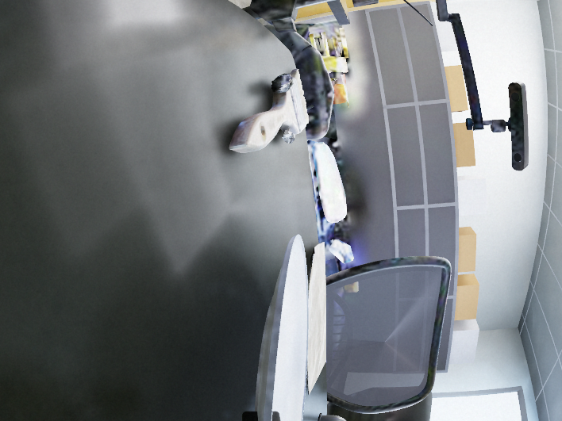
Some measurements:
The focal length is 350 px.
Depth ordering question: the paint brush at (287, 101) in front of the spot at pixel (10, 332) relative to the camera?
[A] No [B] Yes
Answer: A
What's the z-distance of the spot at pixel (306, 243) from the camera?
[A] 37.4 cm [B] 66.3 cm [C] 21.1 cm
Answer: A
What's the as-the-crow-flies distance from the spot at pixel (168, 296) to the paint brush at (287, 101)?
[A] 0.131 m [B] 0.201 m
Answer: B
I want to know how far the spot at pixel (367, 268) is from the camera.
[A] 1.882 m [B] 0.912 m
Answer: B
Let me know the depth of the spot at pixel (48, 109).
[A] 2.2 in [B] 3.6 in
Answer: B
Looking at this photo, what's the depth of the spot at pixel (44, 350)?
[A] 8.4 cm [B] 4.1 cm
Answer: A
